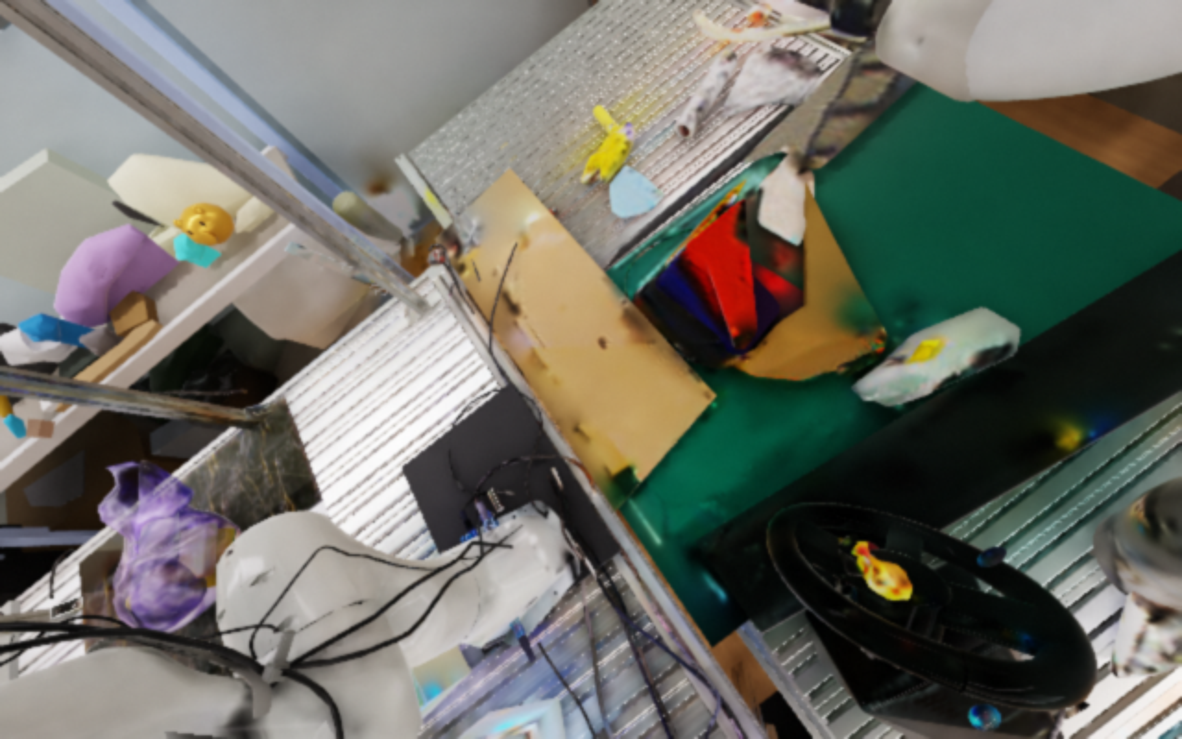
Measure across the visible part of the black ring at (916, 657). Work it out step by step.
True span ≈ 22.9 cm
Edges: (895, 729), (952, 535)
Span in the image = √((952 − 895)² + (729 − 535)²) = 202 px
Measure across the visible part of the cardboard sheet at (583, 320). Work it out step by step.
True span ≈ 25.6 cm
Edges: (524, 374), (619, 288)
Span in the image = √((619 − 524)² + (374 − 288)²) = 128 px
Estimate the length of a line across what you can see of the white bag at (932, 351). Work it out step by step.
True span ≈ 9.1 cm
Edges: (923, 330), (947, 386)
Span in the image = √((947 − 923)² + (386 − 330)²) = 61 px
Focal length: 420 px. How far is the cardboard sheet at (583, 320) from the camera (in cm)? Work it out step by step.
Depth = focal length × true span ÷ span in the image = 420 × 25.6 ÷ 128 = 84.0 cm
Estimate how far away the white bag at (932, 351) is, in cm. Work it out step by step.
Depth = focal length × true span ÷ span in the image = 420 × 9.1 ÷ 61 = 62.7 cm
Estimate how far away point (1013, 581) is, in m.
0.454
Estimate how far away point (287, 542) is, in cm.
37.8
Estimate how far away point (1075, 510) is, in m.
0.562
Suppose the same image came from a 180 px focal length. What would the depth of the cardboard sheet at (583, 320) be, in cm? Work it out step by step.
Depth = focal length × true span ÷ span in the image = 180 × 25.6 ÷ 128 = 36.0 cm
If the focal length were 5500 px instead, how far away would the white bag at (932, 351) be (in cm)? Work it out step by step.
Depth = focal length × true span ÷ span in the image = 5500 × 9.1 ÷ 61 = 820.5 cm
